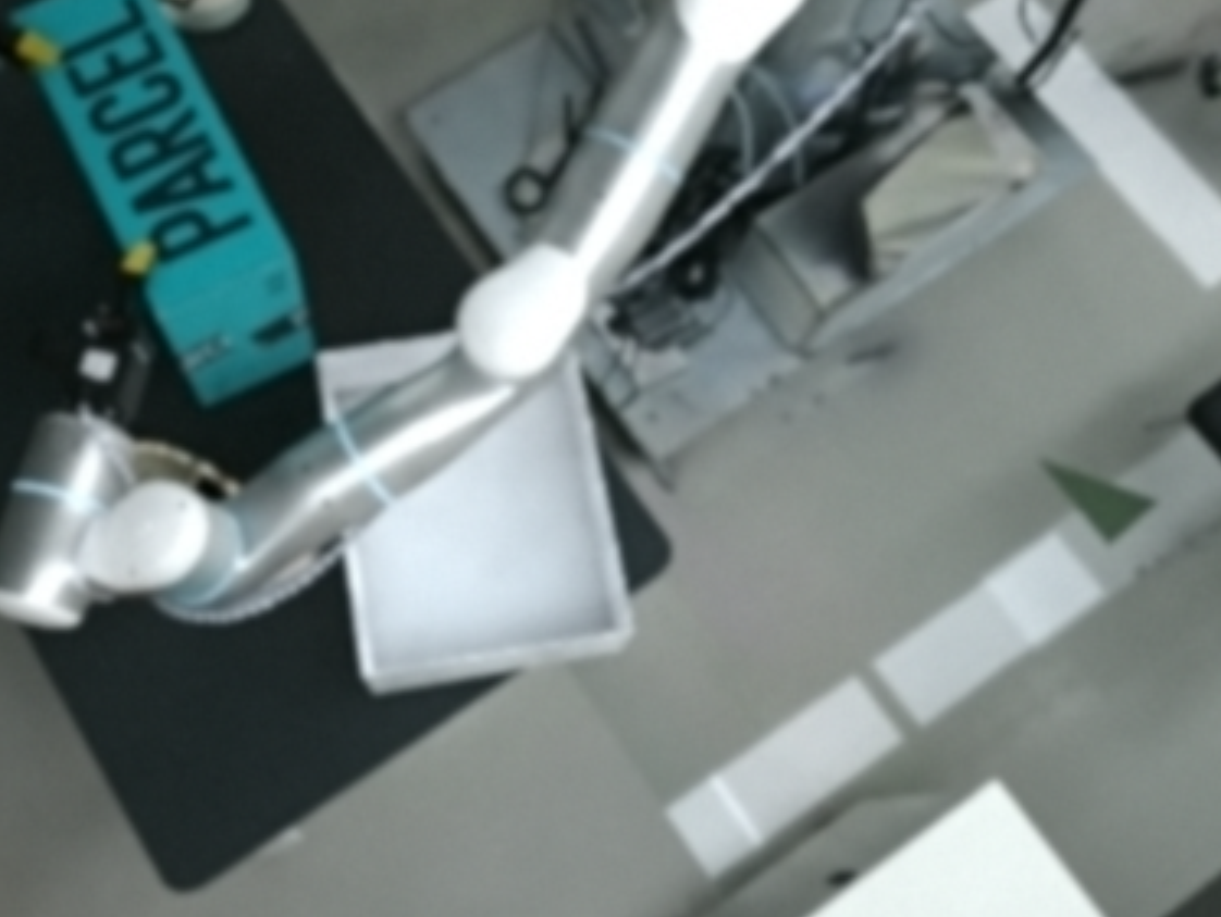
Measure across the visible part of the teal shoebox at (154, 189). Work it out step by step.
Physical size: about 14.8 cm
Opposite edges: (107, 213), (234, 150)
Size in pixels = sqrt((234 - 107)^2 + (213 - 150)^2) = 142 px
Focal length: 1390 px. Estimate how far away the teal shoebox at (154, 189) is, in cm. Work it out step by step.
Depth = focal length * physical size / size in pixels = 1390 * 14.8 / 142 = 144.9 cm
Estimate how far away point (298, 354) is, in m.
1.676
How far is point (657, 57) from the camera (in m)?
1.250
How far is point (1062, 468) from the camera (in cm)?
244.1
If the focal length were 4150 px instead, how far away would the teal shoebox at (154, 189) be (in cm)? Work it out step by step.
Depth = focal length * physical size / size in pixels = 4150 * 14.8 / 142 = 432.5 cm
